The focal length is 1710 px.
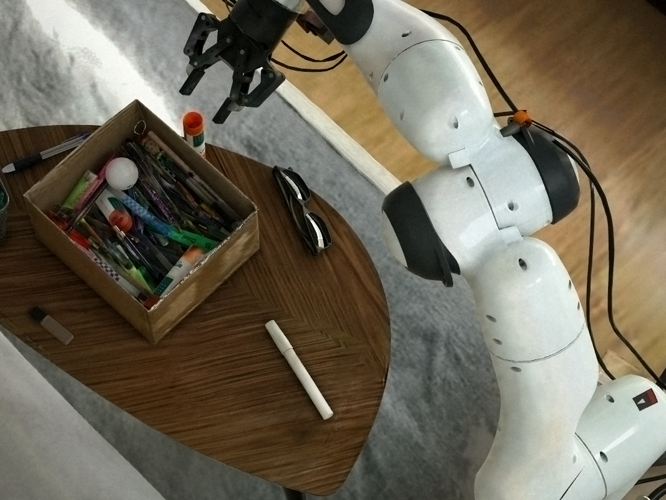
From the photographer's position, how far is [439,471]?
8.655 feet

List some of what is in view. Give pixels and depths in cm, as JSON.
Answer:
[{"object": "white marker", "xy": [316, 400], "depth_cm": 215.3}]

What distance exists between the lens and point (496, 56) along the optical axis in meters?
3.515

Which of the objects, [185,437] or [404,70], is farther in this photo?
[185,437]

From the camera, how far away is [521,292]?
1764 millimetres

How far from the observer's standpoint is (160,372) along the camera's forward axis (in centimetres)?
217.6

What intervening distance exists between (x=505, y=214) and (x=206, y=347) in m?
0.546

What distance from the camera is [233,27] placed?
2170 millimetres

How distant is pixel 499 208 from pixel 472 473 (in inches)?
36.73

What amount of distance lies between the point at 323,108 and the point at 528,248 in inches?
67.42

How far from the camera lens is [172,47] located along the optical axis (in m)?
2.981

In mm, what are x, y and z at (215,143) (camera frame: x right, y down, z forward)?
(-198, -179, 2876)

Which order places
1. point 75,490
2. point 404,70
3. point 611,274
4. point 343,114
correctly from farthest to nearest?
point 343,114
point 75,490
point 611,274
point 404,70

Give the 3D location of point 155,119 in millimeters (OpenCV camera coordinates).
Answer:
(-231, -170, 2220)

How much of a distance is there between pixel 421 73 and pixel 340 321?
498 mm

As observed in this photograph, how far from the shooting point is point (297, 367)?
2.170 m

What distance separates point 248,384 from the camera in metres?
2.173

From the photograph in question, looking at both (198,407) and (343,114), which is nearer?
(198,407)
